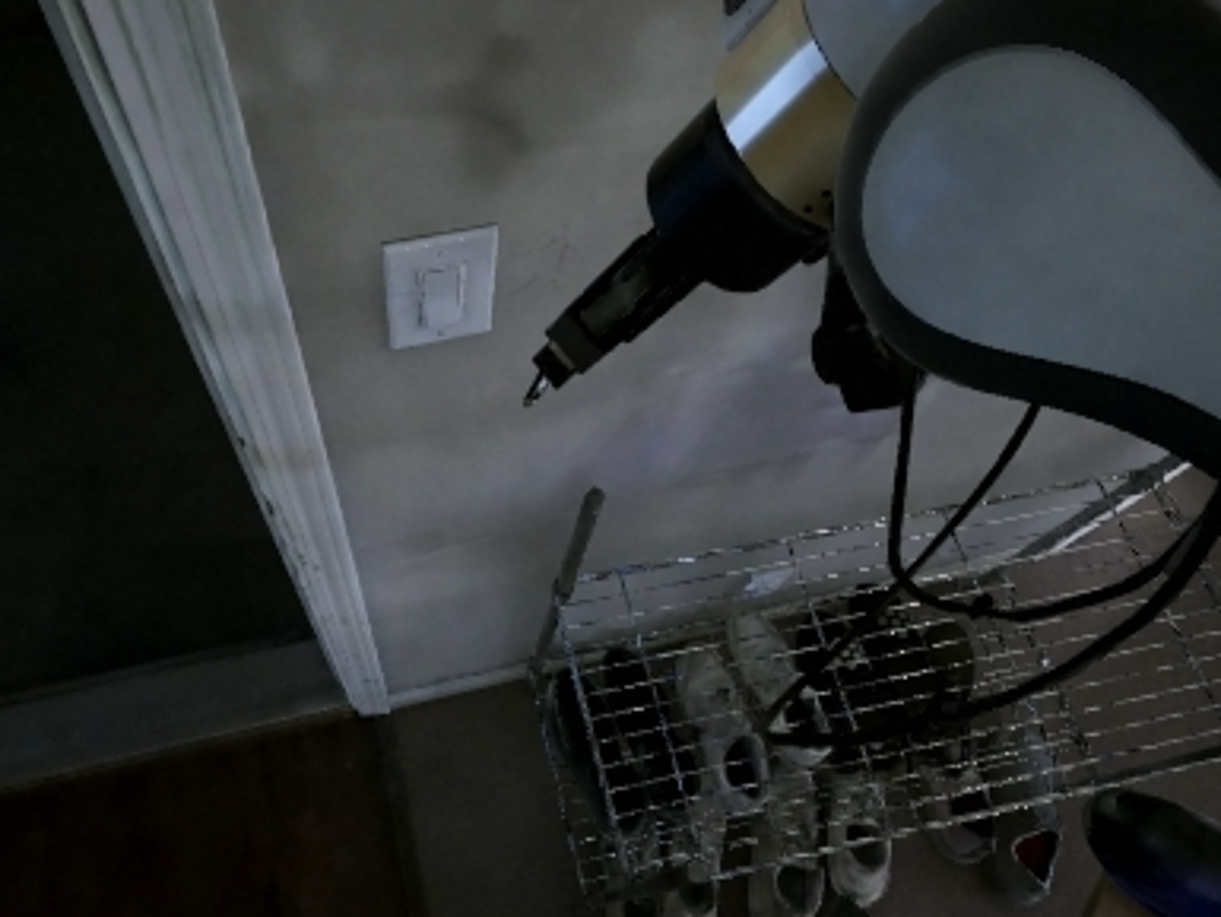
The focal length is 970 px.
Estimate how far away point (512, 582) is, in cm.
134.4
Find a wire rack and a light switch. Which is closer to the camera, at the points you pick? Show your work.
Wire rack: pixel (578, 537), depth ≈ 111.8 cm
Light switch: pixel (480, 277), depth ≈ 68.6 cm
Comparison: 68.6 < 111.8
Answer: light switch
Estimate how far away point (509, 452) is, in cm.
96.9
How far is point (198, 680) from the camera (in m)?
1.794
